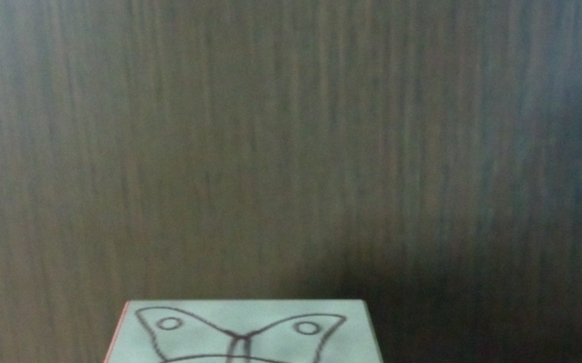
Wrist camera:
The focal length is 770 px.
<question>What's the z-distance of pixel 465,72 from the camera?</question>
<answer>12.7 centimetres</answer>
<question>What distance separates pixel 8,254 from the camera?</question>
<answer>13.5 centimetres</answer>
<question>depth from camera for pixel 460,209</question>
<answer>13.5 centimetres</answer>
